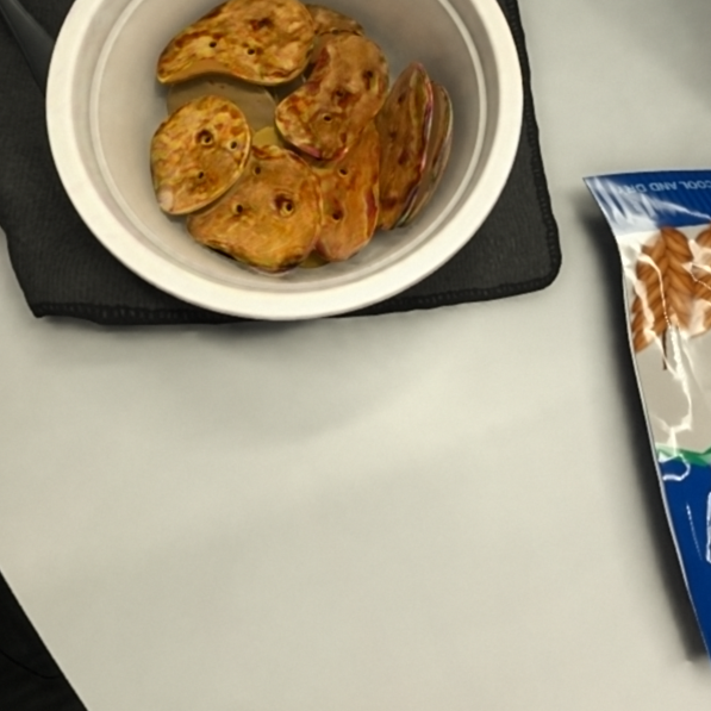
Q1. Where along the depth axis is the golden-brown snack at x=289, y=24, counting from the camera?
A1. 23.7cm

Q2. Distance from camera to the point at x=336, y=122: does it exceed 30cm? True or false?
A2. False

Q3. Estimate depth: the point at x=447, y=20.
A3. 22.1cm

